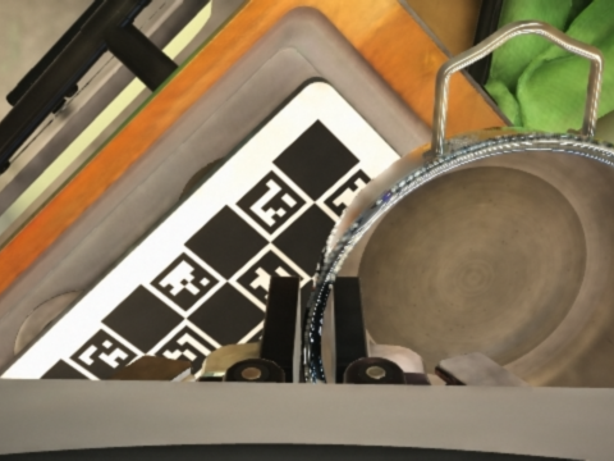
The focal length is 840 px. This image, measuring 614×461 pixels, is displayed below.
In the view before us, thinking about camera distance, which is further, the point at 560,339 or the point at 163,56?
the point at 163,56

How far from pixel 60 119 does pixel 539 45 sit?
36.7cm

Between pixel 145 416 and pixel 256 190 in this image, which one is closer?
pixel 145 416

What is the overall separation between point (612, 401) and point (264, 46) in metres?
0.274

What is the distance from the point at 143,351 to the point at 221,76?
0.100m

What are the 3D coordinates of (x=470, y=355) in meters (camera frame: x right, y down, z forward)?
(0.031, 0.024, 0.160)

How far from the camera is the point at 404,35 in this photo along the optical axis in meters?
0.295

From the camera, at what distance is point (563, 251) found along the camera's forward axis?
8.68 inches

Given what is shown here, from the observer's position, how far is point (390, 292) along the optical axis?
0.218 metres

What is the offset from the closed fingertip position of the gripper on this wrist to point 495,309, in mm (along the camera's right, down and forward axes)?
(49, 2, 19)

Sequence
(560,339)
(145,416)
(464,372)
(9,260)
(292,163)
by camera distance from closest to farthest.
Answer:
1. (145,416)
2. (464,372)
3. (560,339)
4. (292,163)
5. (9,260)

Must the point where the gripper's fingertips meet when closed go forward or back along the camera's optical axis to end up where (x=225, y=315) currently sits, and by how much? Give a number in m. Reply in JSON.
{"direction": "forward", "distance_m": 0.078}

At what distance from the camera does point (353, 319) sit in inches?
7.25

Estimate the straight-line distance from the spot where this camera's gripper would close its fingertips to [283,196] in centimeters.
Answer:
6.8

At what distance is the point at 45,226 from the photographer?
1.032 feet

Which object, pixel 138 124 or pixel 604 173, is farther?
pixel 138 124

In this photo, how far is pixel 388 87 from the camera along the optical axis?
0.990ft

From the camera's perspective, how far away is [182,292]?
279 mm

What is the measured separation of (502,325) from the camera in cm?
22.8

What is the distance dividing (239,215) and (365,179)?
0.042 meters

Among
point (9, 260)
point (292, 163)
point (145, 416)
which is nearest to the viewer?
point (145, 416)

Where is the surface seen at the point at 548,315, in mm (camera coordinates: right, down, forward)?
(66, 23, 229)

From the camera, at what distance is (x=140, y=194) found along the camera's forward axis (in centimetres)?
29.6

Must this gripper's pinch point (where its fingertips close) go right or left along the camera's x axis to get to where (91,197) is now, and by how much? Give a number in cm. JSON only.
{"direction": "left", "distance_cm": 8.2}

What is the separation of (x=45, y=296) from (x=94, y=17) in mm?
115

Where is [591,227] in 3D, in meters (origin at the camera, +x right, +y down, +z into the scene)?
(0.075, -0.001, 0.219)

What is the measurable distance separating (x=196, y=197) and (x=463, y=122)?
109mm
